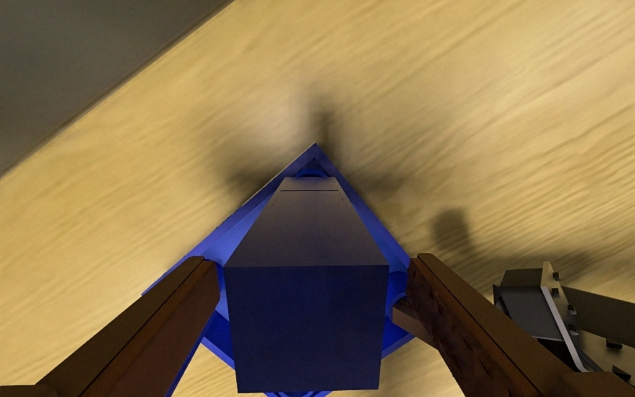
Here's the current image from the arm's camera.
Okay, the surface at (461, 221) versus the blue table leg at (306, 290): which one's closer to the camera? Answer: blue table leg at (306, 290)
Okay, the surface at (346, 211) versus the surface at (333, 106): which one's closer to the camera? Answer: surface at (346, 211)
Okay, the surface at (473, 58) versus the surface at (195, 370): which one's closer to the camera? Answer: surface at (473, 58)
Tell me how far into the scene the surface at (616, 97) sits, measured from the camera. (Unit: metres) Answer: 0.162
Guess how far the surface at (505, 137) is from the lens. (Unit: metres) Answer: 0.167
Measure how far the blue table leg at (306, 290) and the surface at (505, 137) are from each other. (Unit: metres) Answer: 0.198
